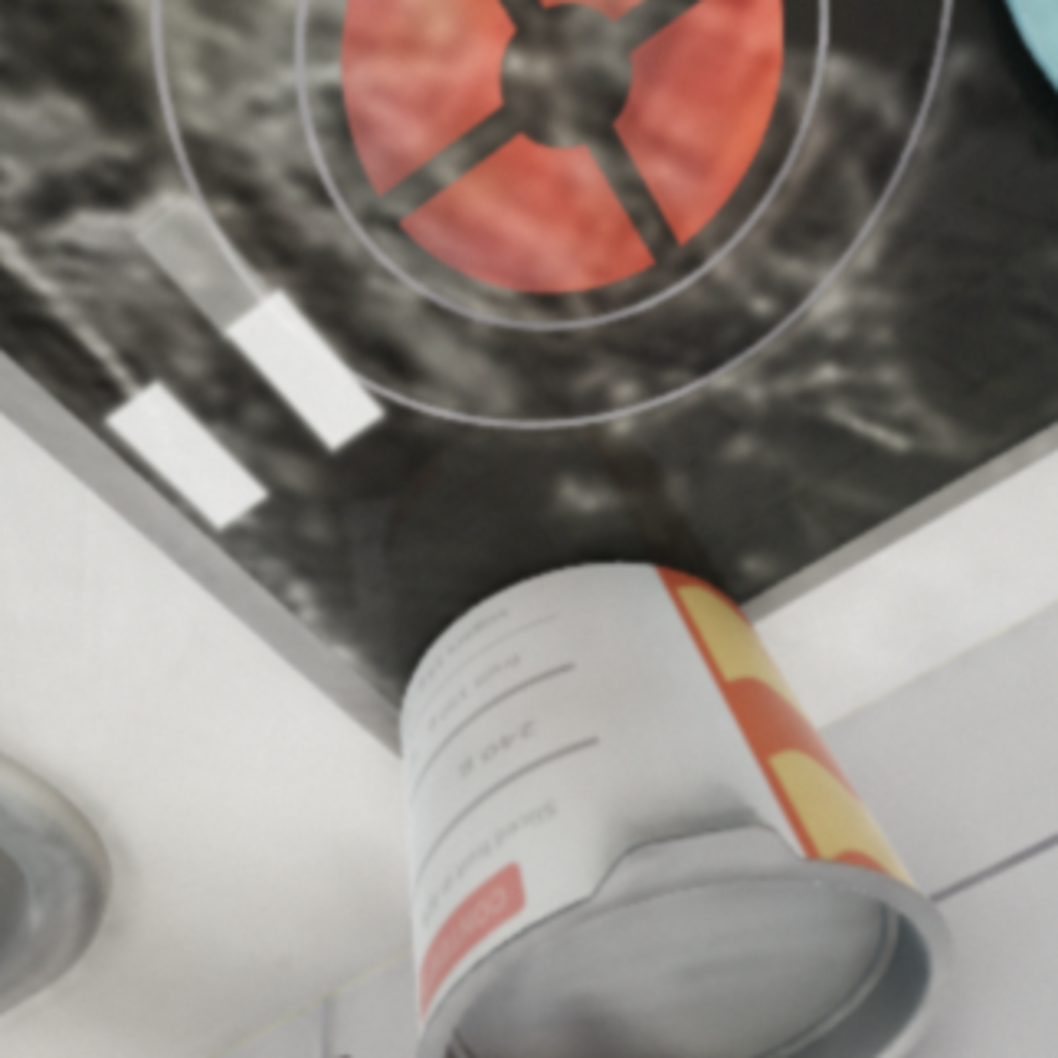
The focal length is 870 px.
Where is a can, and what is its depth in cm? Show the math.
Position in the image: (610, 810)
Edges: (409, 875), (893, 853)
Apparent size = sqrt((893 - 409)^2 + (875 - 853)^2) = 484 px
True size ≈ 5.8 cm
Depth = focal length * true size / apparent size = 870 * 5.8 / 484 = 10.4 cm
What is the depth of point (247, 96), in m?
0.097
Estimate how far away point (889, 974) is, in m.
0.115
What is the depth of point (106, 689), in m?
0.141
